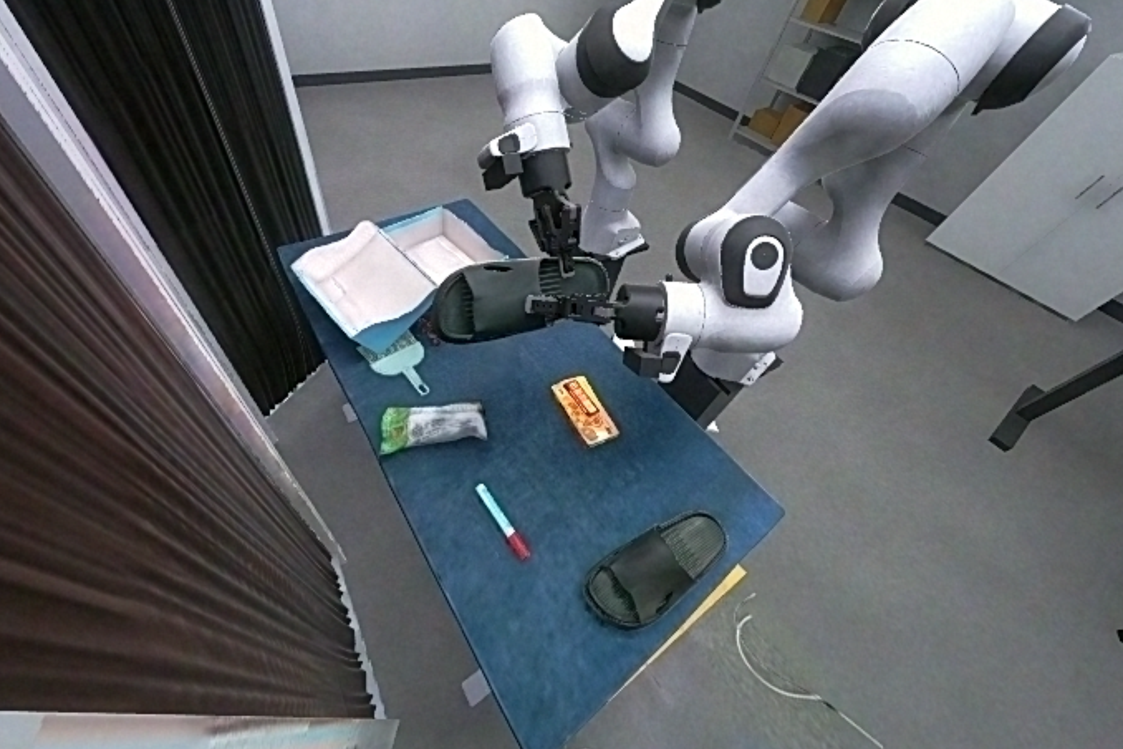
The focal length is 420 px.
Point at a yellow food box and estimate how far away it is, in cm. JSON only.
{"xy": [573, 398], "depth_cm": 88.4}
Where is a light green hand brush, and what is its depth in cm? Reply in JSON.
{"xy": [378, 365], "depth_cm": 88.4}
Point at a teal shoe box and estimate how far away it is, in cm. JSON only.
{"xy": [388, 264], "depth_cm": 99.8}
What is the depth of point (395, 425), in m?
0.79
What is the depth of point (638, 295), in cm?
52.9
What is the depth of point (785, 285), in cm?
51.9
